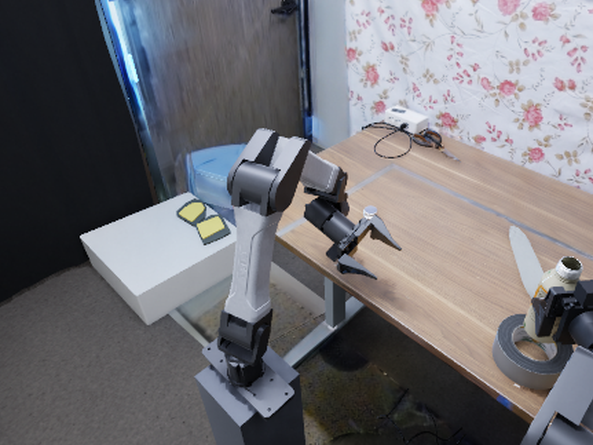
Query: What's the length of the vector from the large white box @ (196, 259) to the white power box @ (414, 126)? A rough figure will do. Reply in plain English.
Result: Roughly 1.1 meters in a straight line.
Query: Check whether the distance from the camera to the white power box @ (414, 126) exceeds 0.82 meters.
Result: Yes.
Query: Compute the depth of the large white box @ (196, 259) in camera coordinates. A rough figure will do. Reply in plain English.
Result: Approximately 2.2 meters.
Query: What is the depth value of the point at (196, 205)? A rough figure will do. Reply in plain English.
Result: Its depth is about 2.4 meters.
